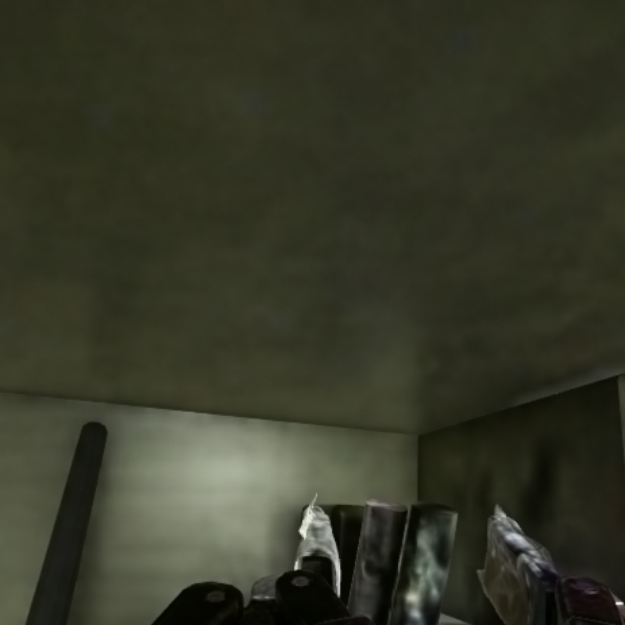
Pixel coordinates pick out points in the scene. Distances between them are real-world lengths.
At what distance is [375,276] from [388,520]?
9.3cm

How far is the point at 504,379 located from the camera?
0.181 m

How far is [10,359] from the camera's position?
0.192 m

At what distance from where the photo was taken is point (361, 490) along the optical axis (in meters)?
0.270

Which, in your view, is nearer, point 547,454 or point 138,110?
point 138,110

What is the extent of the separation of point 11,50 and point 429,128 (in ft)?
0.168

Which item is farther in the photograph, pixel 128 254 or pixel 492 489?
pixel 492 489

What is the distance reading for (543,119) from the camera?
7.1 cm

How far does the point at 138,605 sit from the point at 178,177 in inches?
8.49

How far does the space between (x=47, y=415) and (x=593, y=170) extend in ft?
0.804

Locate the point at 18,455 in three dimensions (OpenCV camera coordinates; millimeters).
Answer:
(-135, 66, 236)

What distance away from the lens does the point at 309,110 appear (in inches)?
2.84

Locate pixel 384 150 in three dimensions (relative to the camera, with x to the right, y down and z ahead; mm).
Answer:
(10, -22, 78)

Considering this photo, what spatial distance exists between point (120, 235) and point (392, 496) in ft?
0.720

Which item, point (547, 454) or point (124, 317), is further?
point (547, 454)

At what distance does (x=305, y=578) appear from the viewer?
4.38 inches

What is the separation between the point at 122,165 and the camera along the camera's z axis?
0.085m

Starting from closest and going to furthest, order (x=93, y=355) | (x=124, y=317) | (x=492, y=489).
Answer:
(x=124, y=317) → (x=93, y=355) → (x=492, y=489)

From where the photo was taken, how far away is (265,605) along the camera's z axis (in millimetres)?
109

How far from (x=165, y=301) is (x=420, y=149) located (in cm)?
7.9

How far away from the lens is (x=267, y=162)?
8.2 cm

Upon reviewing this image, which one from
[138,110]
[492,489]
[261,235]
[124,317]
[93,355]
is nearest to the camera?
[138,110]

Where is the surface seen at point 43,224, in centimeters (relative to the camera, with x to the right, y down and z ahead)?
(-5.0, -1.6, 10.3)
